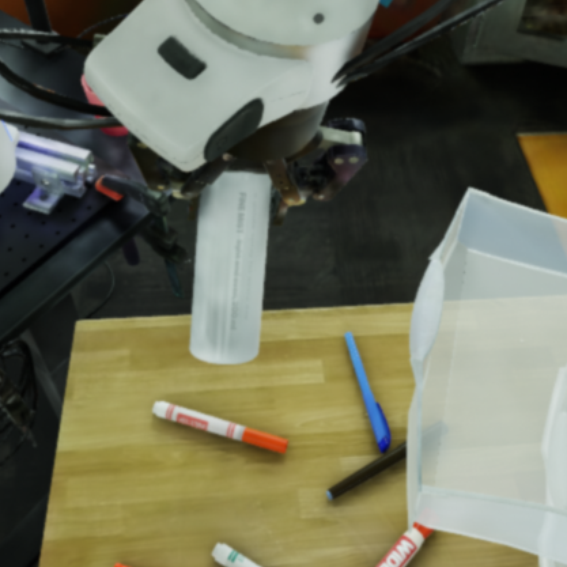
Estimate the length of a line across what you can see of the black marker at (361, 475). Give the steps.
Actual size ≈ 8.6 cm
Edges: (327, 496), (403, 450)
Size in pixels = √((403 - 327)² + (496 - 450)²) = 89 px
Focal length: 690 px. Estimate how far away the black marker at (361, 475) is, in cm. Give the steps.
Distance from the camera = focal length · actual size / size in pixels = 690 · 8.6 / 89 = 66.7 cm
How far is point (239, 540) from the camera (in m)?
0.628
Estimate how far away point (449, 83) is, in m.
2.313
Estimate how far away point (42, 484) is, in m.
1.382
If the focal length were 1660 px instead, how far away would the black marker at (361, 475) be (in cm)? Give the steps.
Distance from the camera = focal length · actual size / size in pixels = 1660 · 8.6 / 89 = 160.4 cm
